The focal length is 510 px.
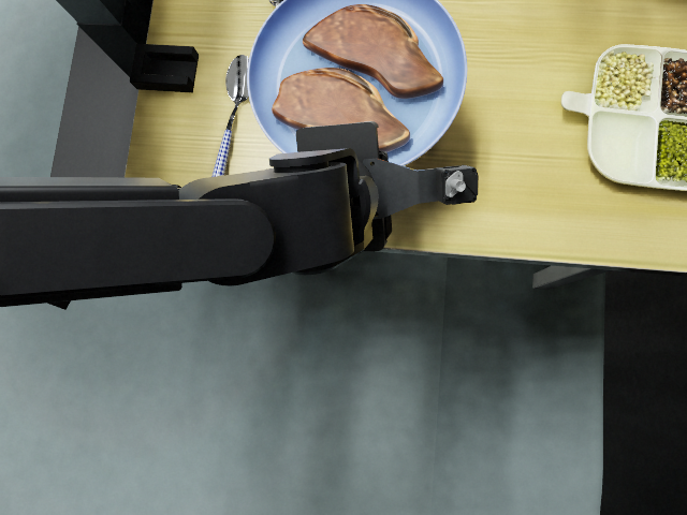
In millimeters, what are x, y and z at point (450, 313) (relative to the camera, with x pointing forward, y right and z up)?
(1306, 276, -146)

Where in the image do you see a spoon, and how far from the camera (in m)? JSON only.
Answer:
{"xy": [238, 94], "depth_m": 0.644}

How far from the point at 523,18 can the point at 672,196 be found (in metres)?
0.28

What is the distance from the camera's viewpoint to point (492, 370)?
1275 mm

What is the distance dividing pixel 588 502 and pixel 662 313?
523 millimetres

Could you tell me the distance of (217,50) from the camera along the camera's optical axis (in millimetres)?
659

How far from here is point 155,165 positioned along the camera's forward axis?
0.64 metres

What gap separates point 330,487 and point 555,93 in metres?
1.05

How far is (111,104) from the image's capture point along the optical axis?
1.21 metres

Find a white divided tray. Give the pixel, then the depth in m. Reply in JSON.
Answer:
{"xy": [614, 155], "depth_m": 0.590}

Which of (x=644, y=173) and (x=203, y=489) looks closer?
(x=644, y=173)

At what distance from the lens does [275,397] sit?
4.301 feet

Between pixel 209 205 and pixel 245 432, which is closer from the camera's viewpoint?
pixel 209 205

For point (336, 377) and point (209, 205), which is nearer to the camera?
point (209, 205)

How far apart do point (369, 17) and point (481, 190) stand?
0.23m

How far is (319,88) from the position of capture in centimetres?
49.8

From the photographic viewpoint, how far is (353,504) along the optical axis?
1253 millimetres

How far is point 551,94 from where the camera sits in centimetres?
61.1

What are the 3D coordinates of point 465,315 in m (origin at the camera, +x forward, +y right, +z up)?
(1.302, 0.314, -0.151)
